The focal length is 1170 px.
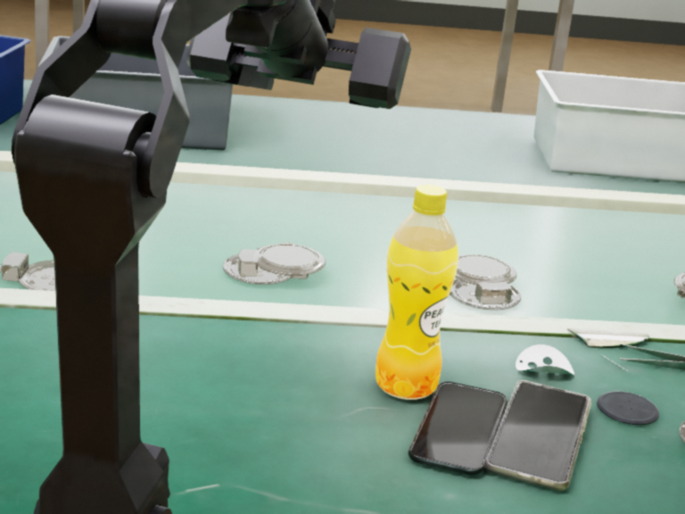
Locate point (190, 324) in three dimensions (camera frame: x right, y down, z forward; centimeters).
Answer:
(-16.9, 7.5, 129.9)

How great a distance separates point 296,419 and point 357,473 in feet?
0.333

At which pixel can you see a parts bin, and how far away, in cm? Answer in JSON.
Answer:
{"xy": [571, 130], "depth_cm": 184.9}

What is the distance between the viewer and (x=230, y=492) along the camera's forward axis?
1022mm

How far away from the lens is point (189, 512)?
990 millimetres

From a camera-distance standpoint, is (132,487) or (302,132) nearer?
(132,487)

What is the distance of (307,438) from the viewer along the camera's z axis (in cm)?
111.0

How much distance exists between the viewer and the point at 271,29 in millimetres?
866

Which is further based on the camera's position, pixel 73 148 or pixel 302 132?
pixel 302 132

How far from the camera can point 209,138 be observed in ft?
5.969

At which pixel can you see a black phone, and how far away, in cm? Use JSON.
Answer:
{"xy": [525, 426], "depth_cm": 114.2}

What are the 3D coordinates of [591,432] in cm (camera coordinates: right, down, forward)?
(24.9, 17.5, 116.8)

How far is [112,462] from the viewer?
72.8 centimetres

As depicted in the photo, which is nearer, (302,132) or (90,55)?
(90,55)

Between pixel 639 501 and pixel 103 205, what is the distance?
0.639 metres

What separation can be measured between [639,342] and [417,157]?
0.644m

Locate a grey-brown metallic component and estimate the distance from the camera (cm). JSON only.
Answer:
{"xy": [299, 260], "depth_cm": 144.8}

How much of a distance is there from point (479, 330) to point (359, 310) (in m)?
0.141

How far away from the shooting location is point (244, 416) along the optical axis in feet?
3.728

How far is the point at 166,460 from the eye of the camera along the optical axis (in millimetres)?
780

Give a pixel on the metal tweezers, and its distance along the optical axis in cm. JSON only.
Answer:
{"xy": [679, 363], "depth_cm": 130.3}

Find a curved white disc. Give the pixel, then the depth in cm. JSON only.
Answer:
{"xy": [545, 351], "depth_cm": 129.4}
